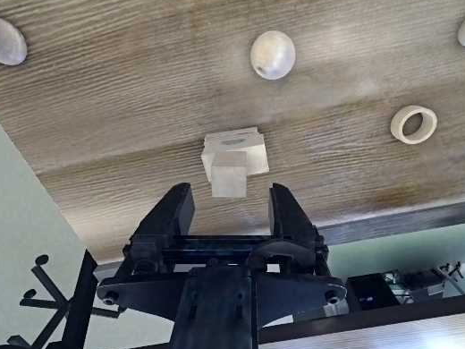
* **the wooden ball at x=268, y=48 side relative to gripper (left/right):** Right
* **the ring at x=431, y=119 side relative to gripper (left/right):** Right
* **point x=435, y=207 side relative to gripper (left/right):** Right
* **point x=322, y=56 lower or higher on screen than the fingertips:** Higher
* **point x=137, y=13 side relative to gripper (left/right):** Left
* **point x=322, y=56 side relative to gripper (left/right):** Right
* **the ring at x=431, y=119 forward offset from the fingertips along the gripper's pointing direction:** 11 cm
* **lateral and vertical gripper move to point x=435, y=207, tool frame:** Right 27 cm / down 10 cm
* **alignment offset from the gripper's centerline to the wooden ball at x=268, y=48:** Right 3 cm / up 10 cm
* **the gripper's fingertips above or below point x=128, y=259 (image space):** Above
